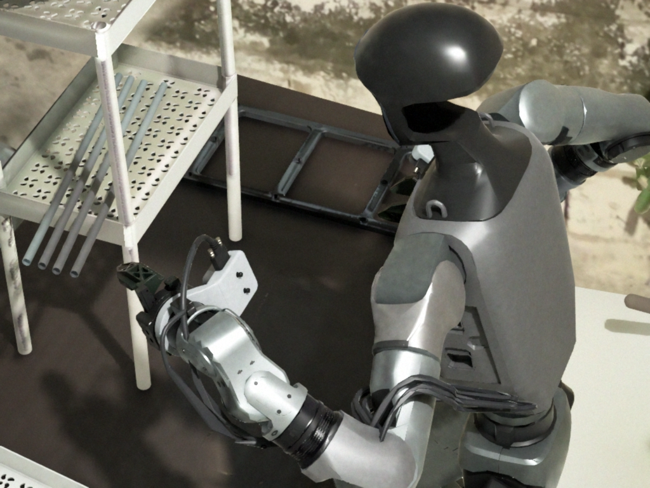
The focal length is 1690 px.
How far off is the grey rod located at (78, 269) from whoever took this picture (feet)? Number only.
5.8
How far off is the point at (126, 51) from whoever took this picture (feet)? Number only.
6.9
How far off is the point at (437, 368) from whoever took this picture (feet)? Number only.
5.3
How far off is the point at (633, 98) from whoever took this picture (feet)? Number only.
6.4
